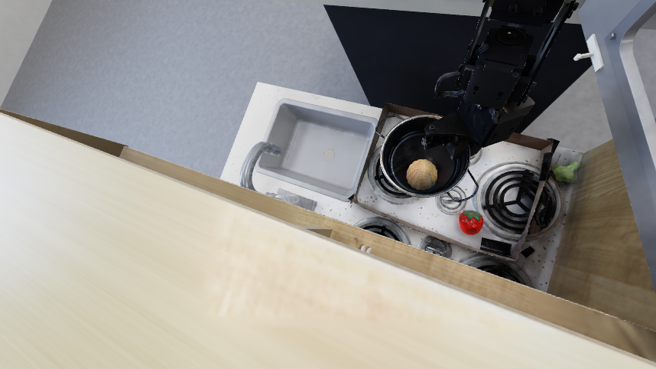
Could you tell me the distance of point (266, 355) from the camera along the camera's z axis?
116 millimetres

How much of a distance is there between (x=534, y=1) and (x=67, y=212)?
29.8 centimetres

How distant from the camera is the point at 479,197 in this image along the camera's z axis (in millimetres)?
454

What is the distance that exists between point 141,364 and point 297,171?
54.7cm

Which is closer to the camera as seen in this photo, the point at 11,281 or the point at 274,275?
the point at 274,275

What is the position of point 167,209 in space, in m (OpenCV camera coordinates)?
(-0.084, 0.013, 0.148)

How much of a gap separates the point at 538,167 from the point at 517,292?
31.3 cm

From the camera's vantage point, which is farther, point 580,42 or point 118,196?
point 580,42

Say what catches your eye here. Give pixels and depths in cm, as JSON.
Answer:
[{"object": "yellow corn", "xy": [417, 175], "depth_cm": 28.4}, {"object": "tap spout", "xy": [267, 147], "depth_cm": 45.9}, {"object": "green broccoli", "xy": [567, 176], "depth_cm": 40.5}]

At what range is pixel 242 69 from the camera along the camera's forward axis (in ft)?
4.92

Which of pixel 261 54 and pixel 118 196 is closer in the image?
pixel 118 196

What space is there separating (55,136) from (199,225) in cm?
14.1

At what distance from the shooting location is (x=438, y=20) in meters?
0.45

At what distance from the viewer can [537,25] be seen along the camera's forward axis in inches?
5.86

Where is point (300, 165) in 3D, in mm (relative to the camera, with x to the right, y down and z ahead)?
(-64, -48, 670)

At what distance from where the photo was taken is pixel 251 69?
58.26 inches

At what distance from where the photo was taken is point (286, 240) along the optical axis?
122 mm

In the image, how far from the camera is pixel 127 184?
162mm
